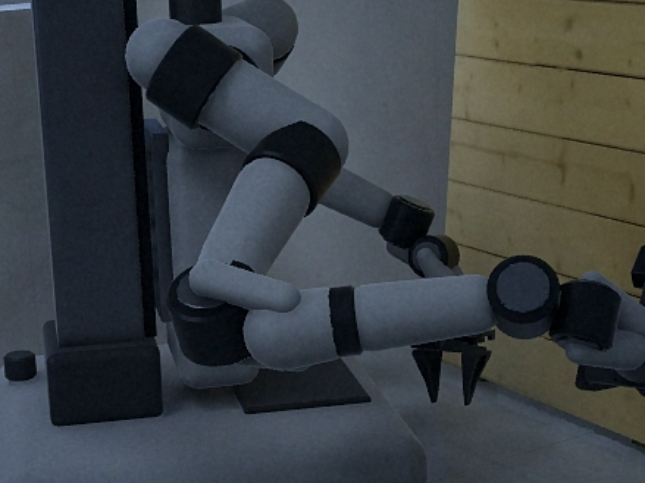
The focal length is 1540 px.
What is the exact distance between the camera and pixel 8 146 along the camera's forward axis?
2277 millimetres

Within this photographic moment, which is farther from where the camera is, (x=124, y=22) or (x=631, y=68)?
(x=631, y=68)

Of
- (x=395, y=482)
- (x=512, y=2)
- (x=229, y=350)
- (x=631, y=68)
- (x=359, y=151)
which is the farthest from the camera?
(x=359, y=151)

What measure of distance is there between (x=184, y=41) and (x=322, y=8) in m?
1.01

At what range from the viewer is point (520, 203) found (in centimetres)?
232.9

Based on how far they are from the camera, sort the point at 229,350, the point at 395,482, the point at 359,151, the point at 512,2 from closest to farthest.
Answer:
1. the point at 229,350
2. the point at 395,482
3. the point at 512,2
4. the point at 359,151

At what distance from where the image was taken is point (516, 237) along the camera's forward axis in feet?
7.69

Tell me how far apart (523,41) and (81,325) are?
34.79 inches

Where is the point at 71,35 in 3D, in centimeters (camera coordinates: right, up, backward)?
(-27.5, 22.5, -167.9)

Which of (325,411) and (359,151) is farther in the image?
(359,151)

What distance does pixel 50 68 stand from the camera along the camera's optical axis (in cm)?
168.2

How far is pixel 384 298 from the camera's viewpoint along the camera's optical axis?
1373mm

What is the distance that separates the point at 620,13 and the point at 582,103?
0.14m

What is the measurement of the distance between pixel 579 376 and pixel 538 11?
0.89 meters

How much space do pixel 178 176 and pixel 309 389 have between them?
0.31 meters

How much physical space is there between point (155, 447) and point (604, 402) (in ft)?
2.59

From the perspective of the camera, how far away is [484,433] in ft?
7.39

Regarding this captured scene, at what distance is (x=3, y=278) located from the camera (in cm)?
230.4

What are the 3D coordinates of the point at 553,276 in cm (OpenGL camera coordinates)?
(20.2, -3.1, -135.9)

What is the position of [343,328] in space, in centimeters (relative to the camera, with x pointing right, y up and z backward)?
(1.8, -7.7, -137.1)

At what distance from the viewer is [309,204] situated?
1577 millimetres

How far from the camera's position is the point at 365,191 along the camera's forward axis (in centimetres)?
210.8

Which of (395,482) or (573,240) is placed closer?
(395,482)
